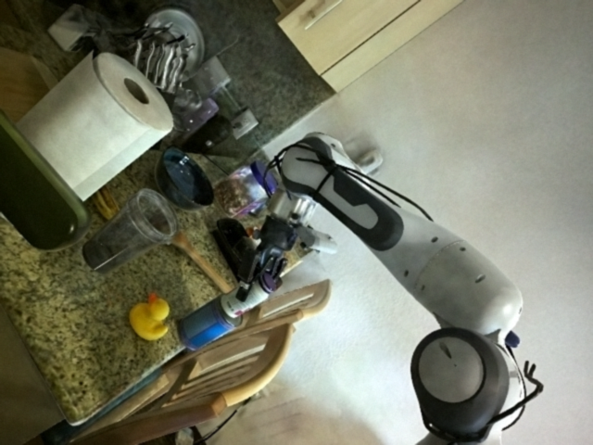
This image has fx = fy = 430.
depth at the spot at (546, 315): 1.54 m
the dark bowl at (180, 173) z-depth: 1.23 m
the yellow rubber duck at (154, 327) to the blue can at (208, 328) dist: 0.11 m
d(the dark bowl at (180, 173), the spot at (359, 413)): 1.22 m
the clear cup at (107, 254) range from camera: 0.75 m
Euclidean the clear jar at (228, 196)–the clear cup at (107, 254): 0.62 m
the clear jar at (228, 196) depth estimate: 1.35 m
